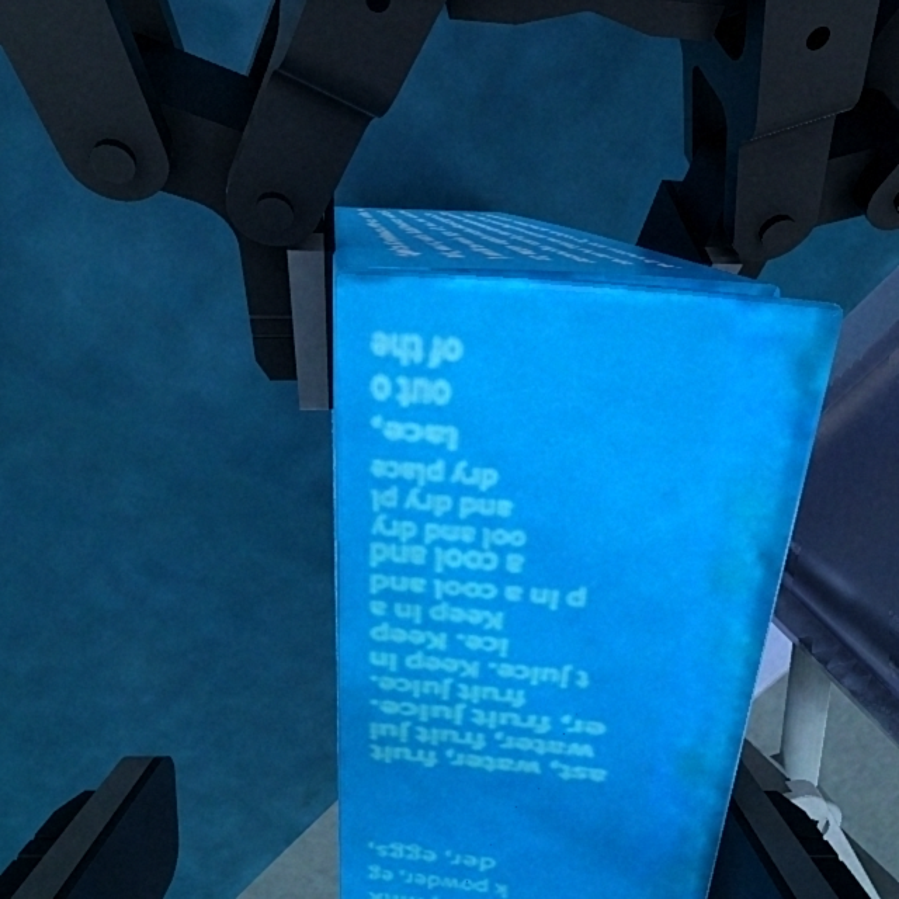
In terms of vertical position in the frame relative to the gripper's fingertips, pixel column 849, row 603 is further up.
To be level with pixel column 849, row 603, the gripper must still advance 24.4 cm.
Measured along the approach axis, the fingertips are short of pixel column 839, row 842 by 20.2 cm.
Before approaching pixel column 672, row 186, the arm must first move 4.1 cm to the right and 10.3 cm up.
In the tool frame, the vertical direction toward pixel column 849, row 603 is down.
